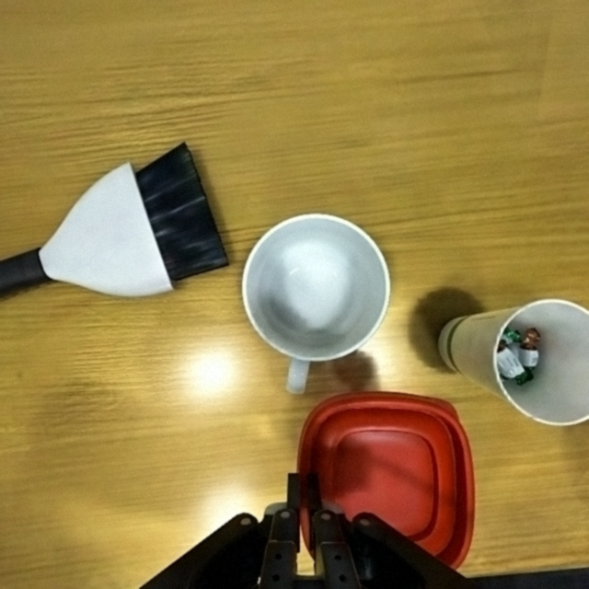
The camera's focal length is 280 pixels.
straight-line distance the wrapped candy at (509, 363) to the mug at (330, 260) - 19 centimetres
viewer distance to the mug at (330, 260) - 31 centimetres
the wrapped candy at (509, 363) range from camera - 25 centimetres
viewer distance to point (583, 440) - 30 centimetres
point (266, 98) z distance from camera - 33 centimetres
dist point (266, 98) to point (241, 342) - 29 centimetres
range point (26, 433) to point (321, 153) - 45 centimetres
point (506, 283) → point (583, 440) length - 18 centimetres
